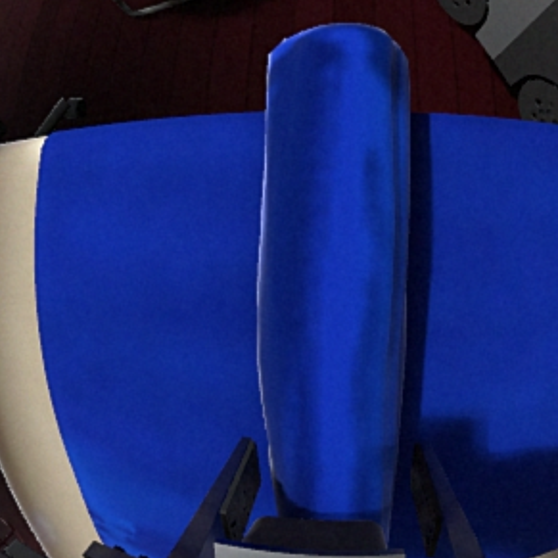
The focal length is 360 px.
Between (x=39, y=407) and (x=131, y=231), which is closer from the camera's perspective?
(x=131, y=231)

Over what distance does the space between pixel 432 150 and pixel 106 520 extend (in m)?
0.301

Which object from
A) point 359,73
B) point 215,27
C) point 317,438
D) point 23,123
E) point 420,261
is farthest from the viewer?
point 23,123

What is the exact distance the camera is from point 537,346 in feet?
0.457

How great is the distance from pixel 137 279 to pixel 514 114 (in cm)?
79.1

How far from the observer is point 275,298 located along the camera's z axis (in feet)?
0.365

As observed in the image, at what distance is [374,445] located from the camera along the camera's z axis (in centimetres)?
11.2

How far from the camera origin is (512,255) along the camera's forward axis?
13.5cm

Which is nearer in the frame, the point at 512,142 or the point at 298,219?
the point at 298,219

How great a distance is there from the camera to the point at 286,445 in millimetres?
118

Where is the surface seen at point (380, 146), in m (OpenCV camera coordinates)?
(0.028, -0.037, 0.094)

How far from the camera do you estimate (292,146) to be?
0.100m

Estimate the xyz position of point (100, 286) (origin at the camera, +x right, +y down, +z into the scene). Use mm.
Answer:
(-88, 7, 164)

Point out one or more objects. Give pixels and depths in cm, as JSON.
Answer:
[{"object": "rolled blue towel", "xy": [330, 315], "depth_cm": 10.3}]

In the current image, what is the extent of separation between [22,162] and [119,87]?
27.08 inches

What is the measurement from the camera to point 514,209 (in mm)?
131

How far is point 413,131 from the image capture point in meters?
0.133

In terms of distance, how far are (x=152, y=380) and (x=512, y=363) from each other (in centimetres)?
17.3
